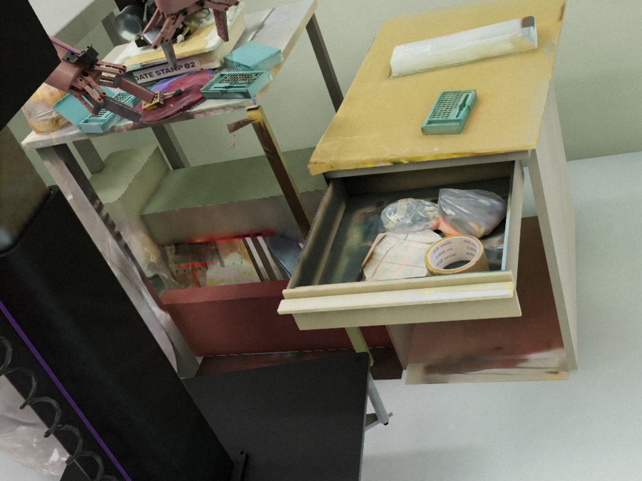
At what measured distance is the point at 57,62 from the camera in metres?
0.845

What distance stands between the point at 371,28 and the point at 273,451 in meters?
1.253

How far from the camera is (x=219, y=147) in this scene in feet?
8.066

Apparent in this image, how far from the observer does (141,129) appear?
2.488 m

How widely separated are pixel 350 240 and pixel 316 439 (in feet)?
1.165

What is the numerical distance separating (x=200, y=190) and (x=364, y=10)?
2.182 ft

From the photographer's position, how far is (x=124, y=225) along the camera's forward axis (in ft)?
6.116

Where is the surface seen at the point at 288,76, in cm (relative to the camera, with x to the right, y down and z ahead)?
(-9.7, -48.3, 222.8)

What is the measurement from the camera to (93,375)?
3.101 ft

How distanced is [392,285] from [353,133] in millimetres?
403

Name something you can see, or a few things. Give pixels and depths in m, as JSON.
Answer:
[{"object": "small teal type holder", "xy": [454, 121], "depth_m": 1.320}, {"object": "brass type holder", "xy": [158, 98], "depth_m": 1.417}, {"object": "teal grid type tray", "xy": [227, 87], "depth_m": 1.379}]

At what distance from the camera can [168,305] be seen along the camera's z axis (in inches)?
75.92

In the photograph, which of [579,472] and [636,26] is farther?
[636,26]

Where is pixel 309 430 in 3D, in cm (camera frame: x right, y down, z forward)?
(-1.9, 31.7, 126.7)

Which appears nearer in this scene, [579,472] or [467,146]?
[467,146]

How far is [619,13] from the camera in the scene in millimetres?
1890

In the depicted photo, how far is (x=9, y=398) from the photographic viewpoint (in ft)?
5.137
